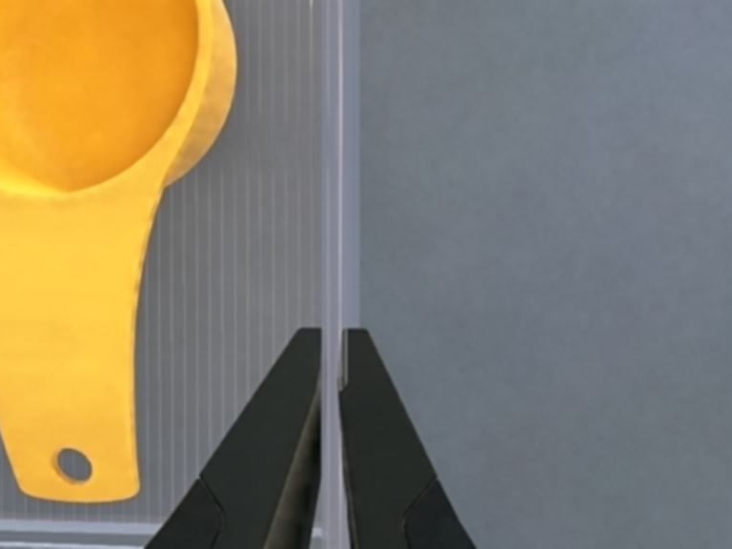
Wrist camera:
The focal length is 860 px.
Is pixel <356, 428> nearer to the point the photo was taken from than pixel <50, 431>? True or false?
True.
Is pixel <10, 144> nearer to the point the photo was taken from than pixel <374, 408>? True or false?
False.
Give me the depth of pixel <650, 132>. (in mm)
Roughly 226 mm.
